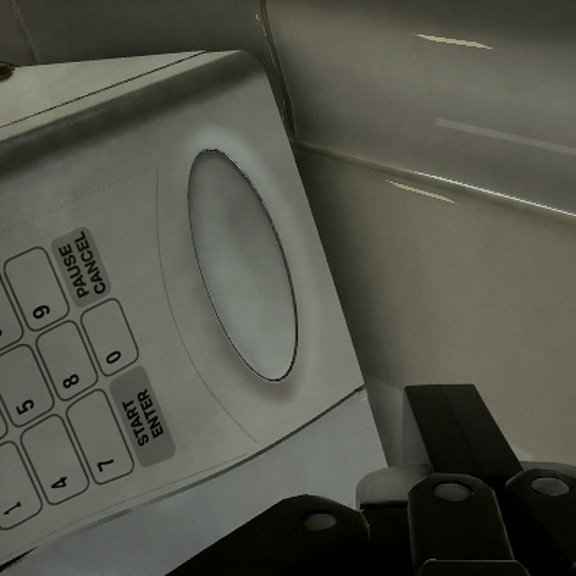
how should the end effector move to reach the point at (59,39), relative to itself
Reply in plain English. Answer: Estimate: 10.8 cm to the left, 6.5 cm up and 21.7 cm forward.
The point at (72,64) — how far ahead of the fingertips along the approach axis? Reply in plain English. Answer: Something like 17.2 cm.
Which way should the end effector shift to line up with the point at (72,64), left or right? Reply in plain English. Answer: My answer: left.
